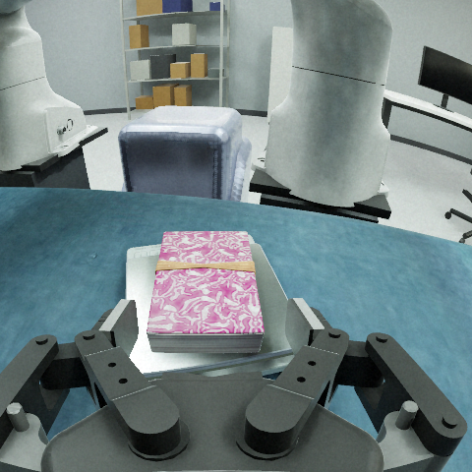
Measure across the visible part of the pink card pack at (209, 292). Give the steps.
Real size ≈ 5.8 cm
Edges: (152, 292), (257, 292)
Size in the image = 257 − 152 = 105 px
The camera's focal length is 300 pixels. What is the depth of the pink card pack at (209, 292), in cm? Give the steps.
Distance from the camera = focal length × real size ÷ size in the image = 300 × 5.8 ÷ 105 = 16.6 cm
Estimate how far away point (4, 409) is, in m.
0.063
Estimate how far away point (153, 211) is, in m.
0.303
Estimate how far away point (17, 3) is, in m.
0.259
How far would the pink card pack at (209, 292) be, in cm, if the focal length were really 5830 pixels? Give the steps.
Distance from the camera = focal length × real size ÷ size in the image = 5830 × 5.8 ÷ 105 = 322.0 cm
